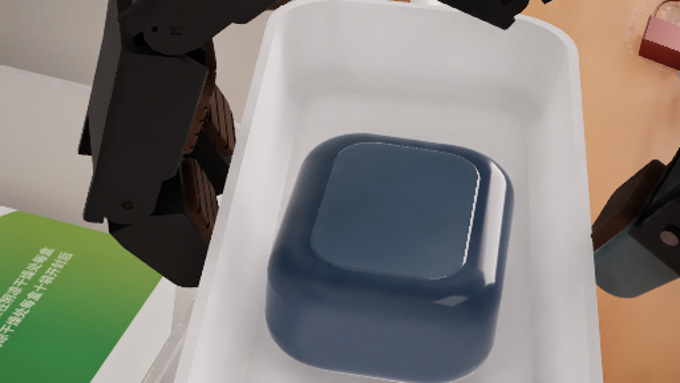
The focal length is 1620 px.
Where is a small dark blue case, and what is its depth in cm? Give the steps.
Location: (396, 283)
Endpoints: (275, 241), (504, 274)
Size in pixels = sqrt((504 - 275)^2 + (274 - 241)^2) = 231 px
Actual size ≈ 4.7 cm
Distance from the camera = focal length * actual size / size in pixels = 1620 * 4.7 / 231 = 33.0 cm
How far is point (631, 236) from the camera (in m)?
0.321
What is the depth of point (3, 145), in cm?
47.2
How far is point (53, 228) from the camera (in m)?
0.452
